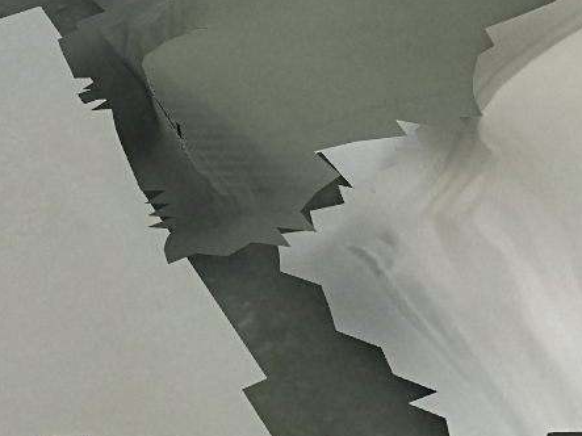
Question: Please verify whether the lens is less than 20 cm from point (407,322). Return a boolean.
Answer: false

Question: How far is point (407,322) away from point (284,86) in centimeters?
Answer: 10.0

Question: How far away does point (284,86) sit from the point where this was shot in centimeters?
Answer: 43.9

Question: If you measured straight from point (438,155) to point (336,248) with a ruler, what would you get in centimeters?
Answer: 5.4

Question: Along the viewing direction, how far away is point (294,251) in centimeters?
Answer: 45.4

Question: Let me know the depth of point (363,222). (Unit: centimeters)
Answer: 45.7

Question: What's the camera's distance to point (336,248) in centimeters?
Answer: 45.0

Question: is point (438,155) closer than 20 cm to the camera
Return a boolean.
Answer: false

